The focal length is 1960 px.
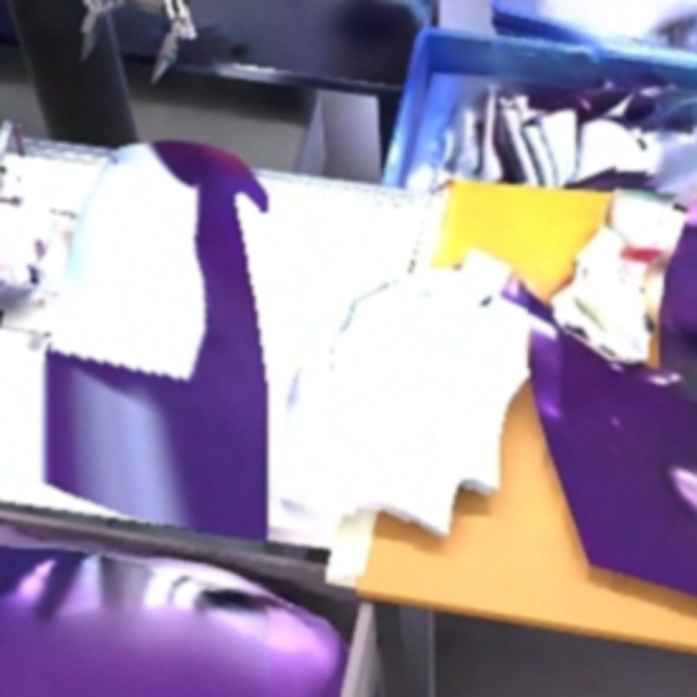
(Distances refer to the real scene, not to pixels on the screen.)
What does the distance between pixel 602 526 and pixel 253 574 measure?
0.420 m

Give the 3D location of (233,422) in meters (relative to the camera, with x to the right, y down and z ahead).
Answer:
(-0.135, 0.088, 2.304)

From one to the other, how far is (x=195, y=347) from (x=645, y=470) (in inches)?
22.11

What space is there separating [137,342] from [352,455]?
1.098 ft

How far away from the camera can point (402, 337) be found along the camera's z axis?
2.263 m

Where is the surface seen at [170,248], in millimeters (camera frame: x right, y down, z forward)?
(-220, -123, 2435)

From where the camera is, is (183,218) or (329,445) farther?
(183,218)

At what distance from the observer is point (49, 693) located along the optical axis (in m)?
2.170

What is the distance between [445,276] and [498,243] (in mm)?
89

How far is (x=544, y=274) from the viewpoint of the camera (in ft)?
7.779

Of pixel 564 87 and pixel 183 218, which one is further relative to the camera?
pixel 564 87

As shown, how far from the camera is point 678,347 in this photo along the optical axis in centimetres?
229.5

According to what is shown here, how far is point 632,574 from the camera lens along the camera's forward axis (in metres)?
2.136

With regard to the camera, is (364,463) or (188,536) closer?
(364,463)

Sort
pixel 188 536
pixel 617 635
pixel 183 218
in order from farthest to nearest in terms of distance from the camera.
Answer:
pixel 188 536 → pixel 183 218 → pixel 617 635

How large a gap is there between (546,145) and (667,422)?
64.7cm

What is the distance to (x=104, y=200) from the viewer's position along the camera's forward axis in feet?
8.125

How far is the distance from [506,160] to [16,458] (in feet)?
2.813

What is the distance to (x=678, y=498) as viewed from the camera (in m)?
2.170

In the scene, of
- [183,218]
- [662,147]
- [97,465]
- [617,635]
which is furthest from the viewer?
[662,147]

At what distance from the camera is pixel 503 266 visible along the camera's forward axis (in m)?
2.372

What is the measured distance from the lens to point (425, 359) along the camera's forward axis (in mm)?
2248

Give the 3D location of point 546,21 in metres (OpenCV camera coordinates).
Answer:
(0.316, -0.521, 3.147)
